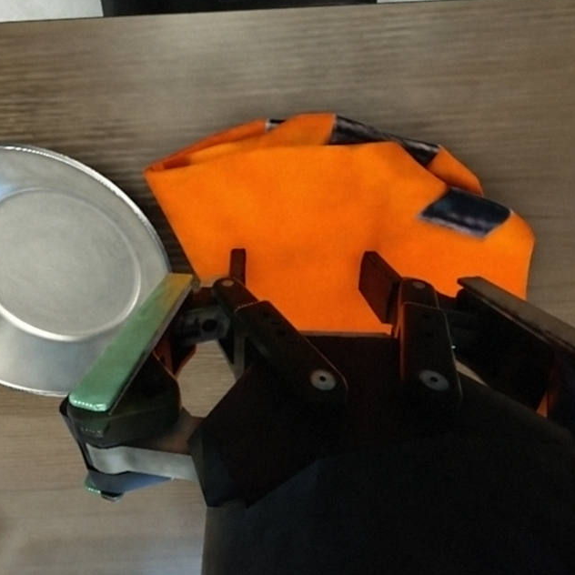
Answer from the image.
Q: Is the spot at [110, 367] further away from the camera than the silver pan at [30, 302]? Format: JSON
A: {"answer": false}
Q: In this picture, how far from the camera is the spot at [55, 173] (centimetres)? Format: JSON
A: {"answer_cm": 12.1}
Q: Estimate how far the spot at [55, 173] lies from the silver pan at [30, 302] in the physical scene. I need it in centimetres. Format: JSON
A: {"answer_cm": 8.5}
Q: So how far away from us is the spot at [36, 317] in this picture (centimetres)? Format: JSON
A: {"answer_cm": 16.8}
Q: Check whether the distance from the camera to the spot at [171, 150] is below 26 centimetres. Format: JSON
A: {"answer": true}
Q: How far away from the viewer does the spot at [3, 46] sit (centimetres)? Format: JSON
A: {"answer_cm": 10.3}
